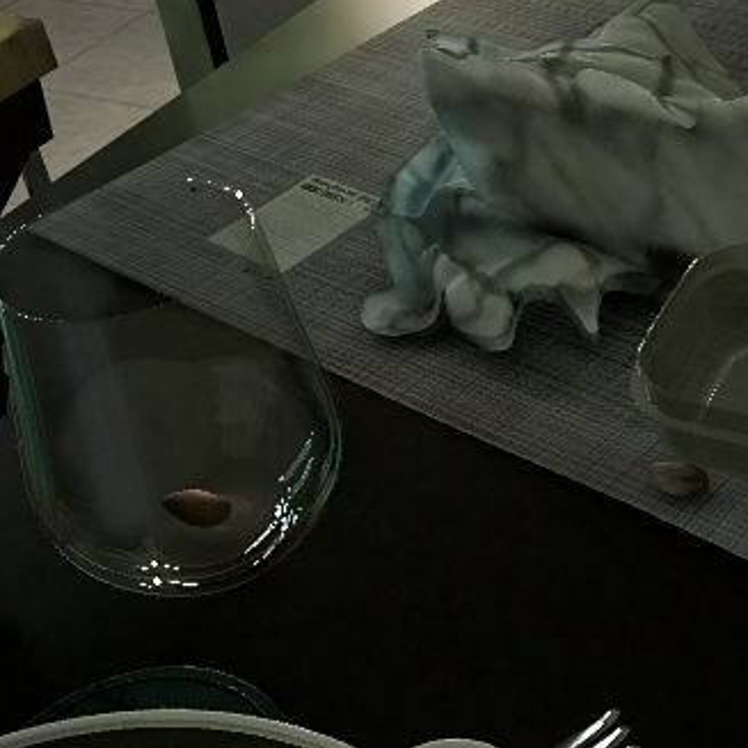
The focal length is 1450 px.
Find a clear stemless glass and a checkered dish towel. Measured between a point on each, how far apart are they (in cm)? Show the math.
Clear stemless glass: at (131, 298), depth ≈ 43.8 cm
Checkered dish towel: at (634, 207), depth ≈ 50.9 cm
Offset in the image plane ≈ 15.7 cm
Depth offset = 50.9 - 43.8 = 7.1 cm
Distance = √(offset in the image plane² + depth offset²) = √(15.7² + 7.1²) = 17.2 cm
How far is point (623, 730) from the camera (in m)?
0.211
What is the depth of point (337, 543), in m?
0.442
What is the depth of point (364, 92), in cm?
68.9
